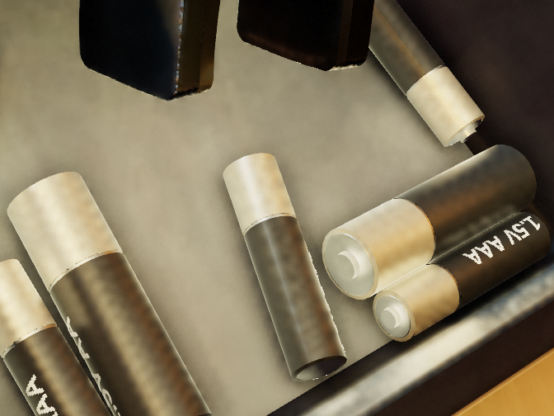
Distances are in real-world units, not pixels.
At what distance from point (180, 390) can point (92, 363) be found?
0.01 meters

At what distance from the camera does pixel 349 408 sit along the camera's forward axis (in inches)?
9.74

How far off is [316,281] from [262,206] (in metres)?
0.02

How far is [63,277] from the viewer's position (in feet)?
0.87

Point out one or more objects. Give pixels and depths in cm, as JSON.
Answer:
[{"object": "large battery", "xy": [57, 225], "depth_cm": 26.7}, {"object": "small battery", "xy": [415, 67], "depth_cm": 32.9}]

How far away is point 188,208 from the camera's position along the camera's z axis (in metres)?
0.30

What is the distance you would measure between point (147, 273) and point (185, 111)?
0.04 meters

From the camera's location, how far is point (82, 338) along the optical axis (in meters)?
0.26

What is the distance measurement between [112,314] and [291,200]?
5.8cm

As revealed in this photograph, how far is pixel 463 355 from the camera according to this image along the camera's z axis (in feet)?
0.81

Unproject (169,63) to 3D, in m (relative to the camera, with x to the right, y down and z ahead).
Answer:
(-0.015, -0.019, 0.219)

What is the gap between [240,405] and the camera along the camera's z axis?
28.0 cm

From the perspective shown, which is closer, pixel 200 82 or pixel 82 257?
pixel 200 82

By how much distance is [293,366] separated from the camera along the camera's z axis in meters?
0.28

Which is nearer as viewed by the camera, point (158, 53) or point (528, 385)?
point (158, 53)

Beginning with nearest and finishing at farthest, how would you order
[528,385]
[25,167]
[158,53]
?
[158,53] < [25,167] < [528,385]

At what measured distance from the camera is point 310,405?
0.28m

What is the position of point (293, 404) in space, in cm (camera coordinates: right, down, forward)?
(0.3, 3.4, 28.4)
